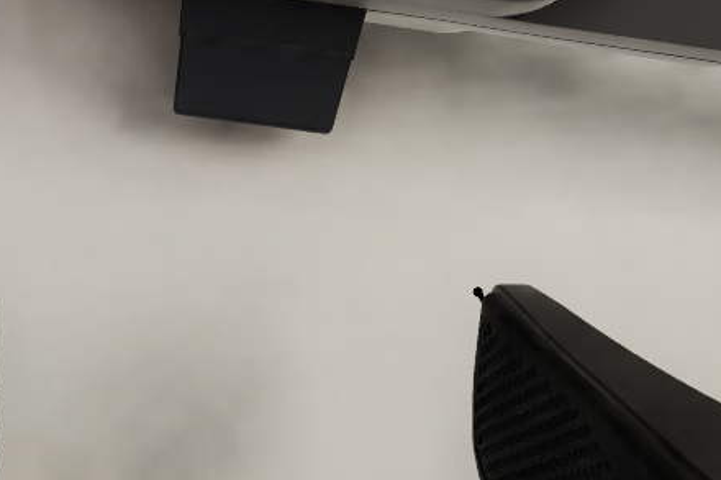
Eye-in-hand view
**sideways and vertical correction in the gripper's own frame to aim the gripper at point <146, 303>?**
left: 15 mm; down: 17 mm

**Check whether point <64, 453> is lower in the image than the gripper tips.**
yes

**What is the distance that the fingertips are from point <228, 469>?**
54 mm

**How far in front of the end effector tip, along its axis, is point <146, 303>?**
43 mm

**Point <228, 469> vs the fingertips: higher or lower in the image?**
lower

